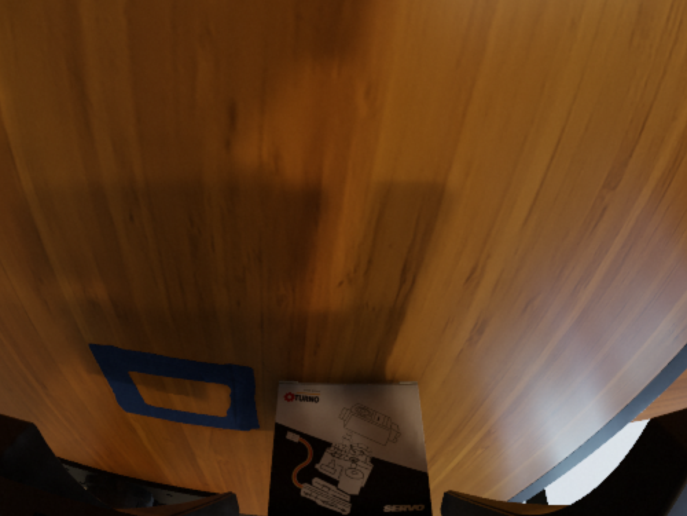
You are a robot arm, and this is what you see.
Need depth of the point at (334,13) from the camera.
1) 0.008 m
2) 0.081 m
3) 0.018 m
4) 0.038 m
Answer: 2) 0.081 m
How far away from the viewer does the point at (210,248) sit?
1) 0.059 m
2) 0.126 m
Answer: 2) 0.126 m
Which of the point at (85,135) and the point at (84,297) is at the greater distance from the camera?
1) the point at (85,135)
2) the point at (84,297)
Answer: 2) the point at (84,297)
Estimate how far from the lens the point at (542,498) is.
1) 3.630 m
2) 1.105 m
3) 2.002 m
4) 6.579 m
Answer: 2) 1.105 m
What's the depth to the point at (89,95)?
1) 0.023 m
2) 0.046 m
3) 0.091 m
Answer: 3) 0.091 m
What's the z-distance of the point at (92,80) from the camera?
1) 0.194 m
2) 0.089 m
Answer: 2) 0.089 m
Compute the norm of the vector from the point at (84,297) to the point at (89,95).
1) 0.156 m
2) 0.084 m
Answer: 2) 0.084 m
